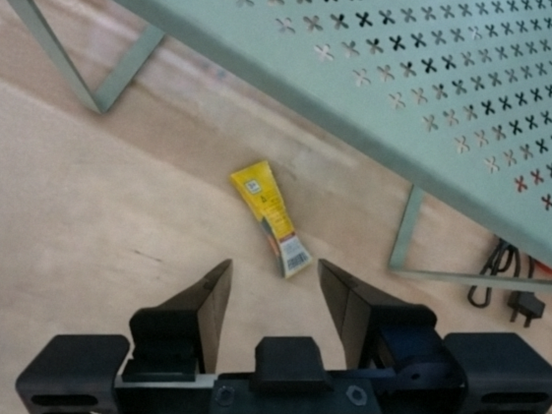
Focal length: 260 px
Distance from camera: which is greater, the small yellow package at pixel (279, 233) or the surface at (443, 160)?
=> small yellow package at pixel (279, 233)
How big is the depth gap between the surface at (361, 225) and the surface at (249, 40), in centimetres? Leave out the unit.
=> 18.0
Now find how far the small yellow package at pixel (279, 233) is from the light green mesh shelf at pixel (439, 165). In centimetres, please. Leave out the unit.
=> 13.0
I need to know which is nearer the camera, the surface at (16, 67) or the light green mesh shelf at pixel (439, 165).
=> light green mesh shelf at pixel (439, 165)
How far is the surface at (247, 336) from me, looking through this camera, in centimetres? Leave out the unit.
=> 21.3
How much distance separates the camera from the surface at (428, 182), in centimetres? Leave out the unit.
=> 10.4
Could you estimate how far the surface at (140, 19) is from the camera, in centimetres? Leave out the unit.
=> 22.6
